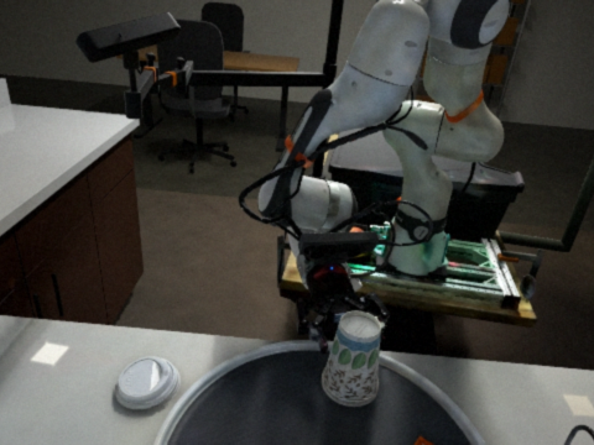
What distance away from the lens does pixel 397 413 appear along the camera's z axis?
27.12 inches

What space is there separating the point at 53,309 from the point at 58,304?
0.049 m

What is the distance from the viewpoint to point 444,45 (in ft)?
2.672

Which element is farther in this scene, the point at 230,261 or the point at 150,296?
the point at 230,261

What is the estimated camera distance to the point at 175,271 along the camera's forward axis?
8.146 feet

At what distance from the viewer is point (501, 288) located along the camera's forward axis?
1107 mm

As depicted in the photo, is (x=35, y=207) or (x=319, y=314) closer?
(x=319, y=314)

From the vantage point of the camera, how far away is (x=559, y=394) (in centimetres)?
77.1

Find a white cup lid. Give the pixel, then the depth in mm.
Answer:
(152, 388), 686 mm

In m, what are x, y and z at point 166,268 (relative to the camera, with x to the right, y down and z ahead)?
(-0.699, 0.249, 2.497)

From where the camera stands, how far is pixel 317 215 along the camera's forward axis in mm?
825

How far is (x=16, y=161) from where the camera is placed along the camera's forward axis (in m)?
1.446

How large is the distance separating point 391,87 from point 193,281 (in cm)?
191.2

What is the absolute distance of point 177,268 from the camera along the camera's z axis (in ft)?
8.217

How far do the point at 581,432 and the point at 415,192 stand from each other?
0.539 m

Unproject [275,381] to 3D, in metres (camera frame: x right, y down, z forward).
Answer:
(-0.034, 0.248, 0.725)

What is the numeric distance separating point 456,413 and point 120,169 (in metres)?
1.606

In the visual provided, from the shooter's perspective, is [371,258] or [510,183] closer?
[371,258]
